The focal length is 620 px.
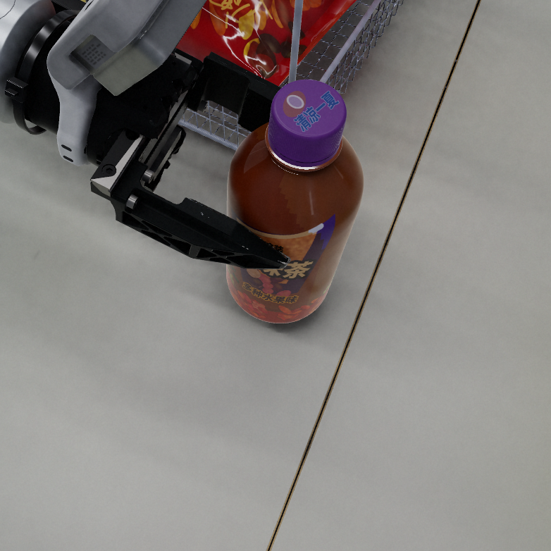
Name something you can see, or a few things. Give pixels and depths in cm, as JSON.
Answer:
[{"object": "purple-capped drink bottle", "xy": [285, 213], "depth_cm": 25.8}]

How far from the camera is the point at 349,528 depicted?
1.082ft

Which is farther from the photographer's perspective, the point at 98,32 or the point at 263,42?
the point at 263,42

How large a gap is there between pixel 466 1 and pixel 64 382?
0.423 m

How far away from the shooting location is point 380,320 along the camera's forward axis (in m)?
0.383

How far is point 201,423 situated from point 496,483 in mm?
166

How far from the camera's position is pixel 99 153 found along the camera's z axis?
0.890 ft

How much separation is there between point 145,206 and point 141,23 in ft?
0.272

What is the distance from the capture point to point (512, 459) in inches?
13.75

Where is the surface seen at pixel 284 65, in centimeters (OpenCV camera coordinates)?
(0.5, -11.9, 35.4)

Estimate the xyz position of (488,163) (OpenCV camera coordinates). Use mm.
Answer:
(148, -78, 438)

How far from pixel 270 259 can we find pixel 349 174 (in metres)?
0.049

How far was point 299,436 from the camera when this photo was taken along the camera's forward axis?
350 mm

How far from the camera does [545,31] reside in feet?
1.628

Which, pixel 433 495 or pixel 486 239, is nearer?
pixel 433 495

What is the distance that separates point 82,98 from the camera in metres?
0.249

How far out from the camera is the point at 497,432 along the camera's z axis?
14.00 inches

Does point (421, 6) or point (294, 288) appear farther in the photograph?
point (421, 6)
